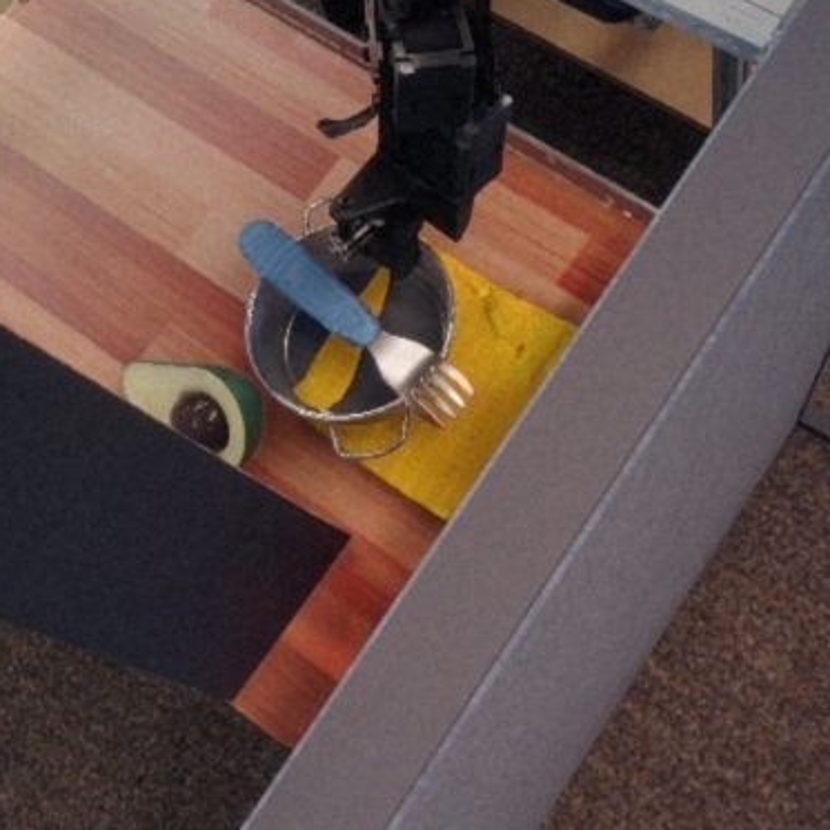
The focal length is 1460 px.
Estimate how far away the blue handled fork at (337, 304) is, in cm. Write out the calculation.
Actual span ≈ 11.1 cm
Edge pixels: (246, 224), (424, 380)
Apparent span = √((424 - 246)² + (380 - 224)²) = 237 px
Depth = focal length × actual span / apparent span = 1460 × 11.1 / 237 = 68.4 cm
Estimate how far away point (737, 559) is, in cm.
114.8
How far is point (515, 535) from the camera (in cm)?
40.1
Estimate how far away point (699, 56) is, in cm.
111.0
